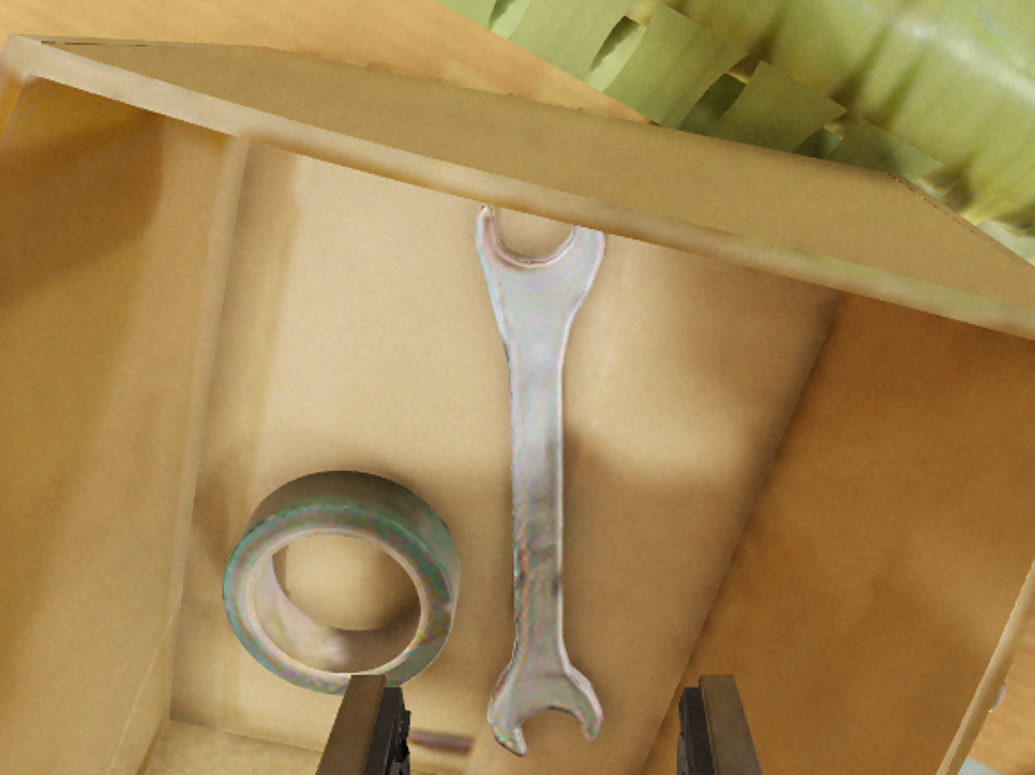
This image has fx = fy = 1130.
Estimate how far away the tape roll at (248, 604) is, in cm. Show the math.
Actual size ~ 5.1 cm
Edge pixels: (241, 532), (449, 635)
Apparent size = sqrt((449 - 241)**2 + (635 - 532)**2) = 232 px
Depth = focal length * actual size / apparent size = 1130 * 5.1 / 232 = 24.8 cm
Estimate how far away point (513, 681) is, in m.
0.27
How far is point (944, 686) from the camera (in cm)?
17.2
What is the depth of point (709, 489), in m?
0.26
